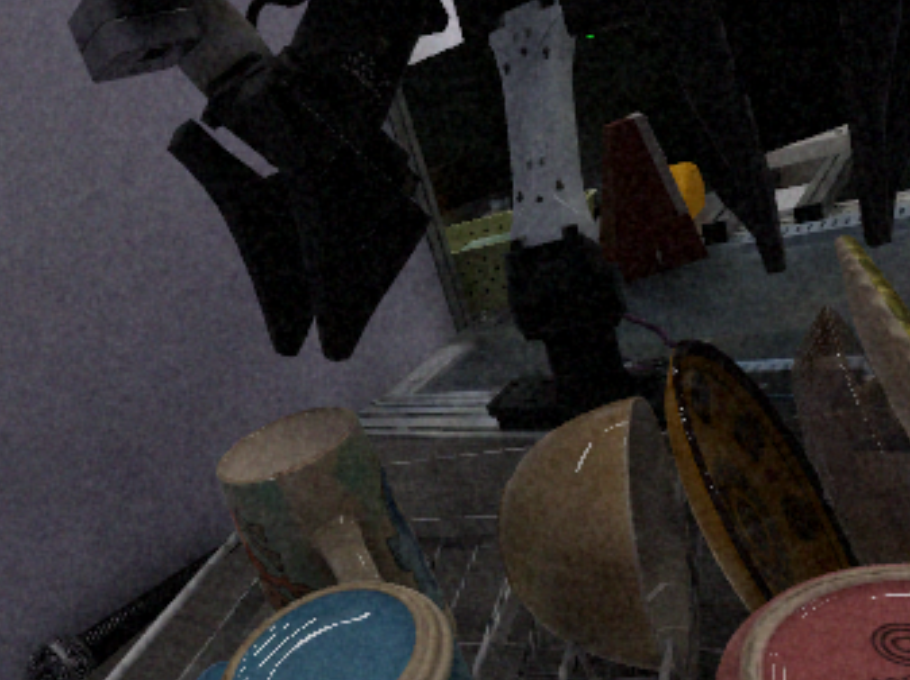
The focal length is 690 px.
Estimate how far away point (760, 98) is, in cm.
28.3
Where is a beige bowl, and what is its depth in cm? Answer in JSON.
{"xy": [625, 535], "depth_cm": 24.4}
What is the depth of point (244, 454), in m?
0.344
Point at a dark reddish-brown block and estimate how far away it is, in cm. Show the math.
Location: (665, 225)
Endpoints: (602, 135), (663, 272)
Size in the image = √((663 - 602)² + (272 - 135)²) = 150 px
Real size ≈ 20.1 cm
Depth = focal length × real size / size in the image = 690 × 20.1 / 150 = 92.5 cm
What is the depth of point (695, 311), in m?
0.759
